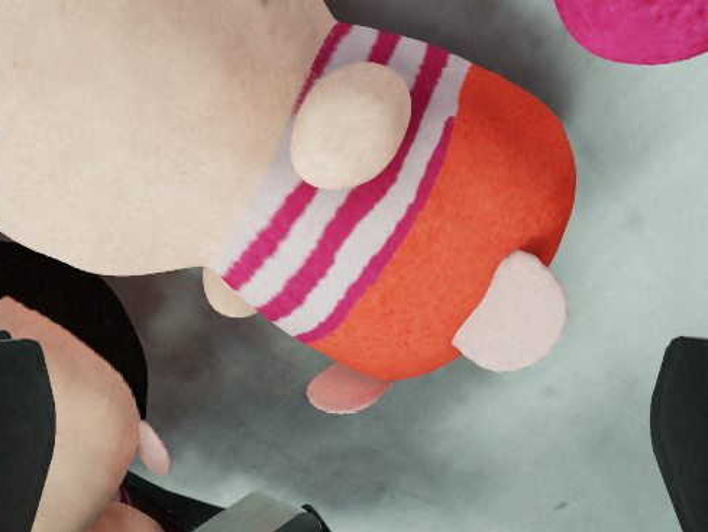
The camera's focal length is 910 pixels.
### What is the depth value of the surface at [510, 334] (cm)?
20.9cm

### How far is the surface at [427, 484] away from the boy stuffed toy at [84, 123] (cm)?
22.7cm

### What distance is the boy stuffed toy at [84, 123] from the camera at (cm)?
17.8cm

